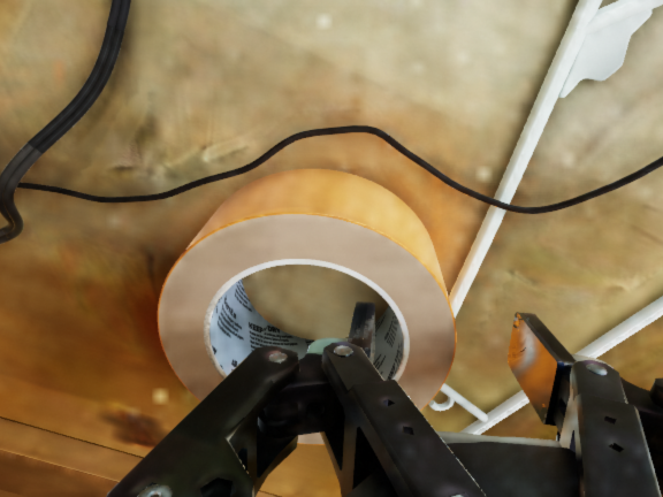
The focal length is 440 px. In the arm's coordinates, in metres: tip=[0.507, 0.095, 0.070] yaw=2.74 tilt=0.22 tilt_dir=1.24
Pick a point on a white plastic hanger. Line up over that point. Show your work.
White plastic hanger: at (573, 61)
Going straight down, the gripper lands at: (426, 266)
Error right in the picture ≈ 0.041 m
Error up in the picture ≈ 0.092 m
Picture right, in the arm's axes = (cos(yaw), sin(yaw)) = (cos(2.74), sin(2.74)) = (-0.920, 0.391)
Picture up, in the arm's axes = (-sin(yaw), cos(yaw)) = (-0.391, -0.920)
Move = error right × picture right + error up × picture up = 0.041 × (-0.920, 0.391) + 0.092 × (-0.391, -0.920) = (-0.074, -0.069) m
Goal = tip + move = (0.507, 0.095) + (-0.074, -0.069) = (0.433, 0.026) m
Distance to move = √((-0.074)² + (-0.069)²) = 0.101 m
Lined up before moving (within 0.02 m)? 0.101 ≥ 0.02, so no
